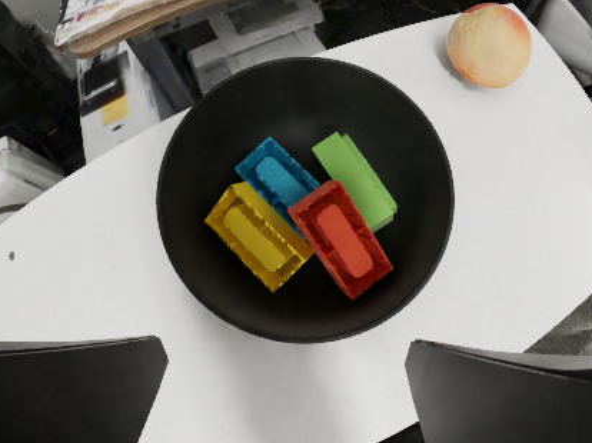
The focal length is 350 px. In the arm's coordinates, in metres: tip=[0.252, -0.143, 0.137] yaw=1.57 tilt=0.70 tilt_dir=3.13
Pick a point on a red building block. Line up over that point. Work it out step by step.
Red building block: pixel (339, 230)
Where the gripper would land: (294, 325)
Error right in the image ≈ 0.025 m
Error up in the image ≈ 0.053 m
Image right, in the arm's axes = (cos(yaw), sin(yaw)) = (cos(1.57), sin(1.57)) = (0.001, 1.000)
Image up, in the arm's axes = (-sin(yaw), cos(yaw)) = (-1.000, 0.001)
Move = error right × image right + error up × image up = 0.025 × (0.001, 1.000) + 0.053 × (-1.000, 0.001) = (-0.053, 0.025) m
Goal = tip + move = (0.252, -0.143) + (-0.053, 0.025) = (0.199, -0.118) m
Length of the move = √((-0.053)² + 0.025²) = 0.059 m
Lined up before the move (within 0.02 m)? 0.059 ≥ 0.02, so no
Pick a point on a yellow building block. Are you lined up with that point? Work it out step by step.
Yellow building block: pixel (240, 206)
Where the gripper would land: (294, 325)
Error right in the image ≈ -0.034 m
Error up in the image ≈ 0.070 m
Image right, in the arm's axes = (cos(yaw), sin(yaw)) = (cos(1.57), sin(1.57)) = (0.001, 1.000)
Image up, in the arm's axes = (-sin(yaw), cos(yaw)) = (-1.000, 0.001)
Move = error right × image right + error up × image up = -0.034 × (0.001, 1.000) + 0.070 × (-1.000, 0.001) = (-0.070, -0.034) m
Goal = tip + move = (0.252, -0.143) + (-0.070, -0.034) = (0.182, -0.177) m
Length of the move = √((-0.070)² + (-0.034)²) = 0.078 m
Lined up (within 0.02 m)? 0.078 ≥ 0.02, so no
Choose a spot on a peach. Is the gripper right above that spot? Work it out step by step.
Peach: pixel (494, 50)
Where the gripper would land: (294, 325)
Error right in the image ≈ 0.145 m
Error up in the image ≈ 0.189 m
Image right, in the arm's axes = (cos(yaw), sin(yaw)) = (cos(1.57), sin(1.57)) = (0.001, 1.000)
Image up, in the arm's axes = (-sin(yaw), cos(yaw)) = (-1.000, 0.001)
Move = error right × image right + error up × image up = 0.145 × (0.001, 1.000) + 0.189 × (-1.000, 0.001) = (-0.189, 0.145) m
Goal = tip + move = (0.252, -0.143) + (-0.189, 0.145) = (0.063, 0.002) m
Length of the move = √((-0.189)² + 0.145²) = 0.238 m
Lined up (within 0.02 m)? 0.238 ≥ 0.02, so no
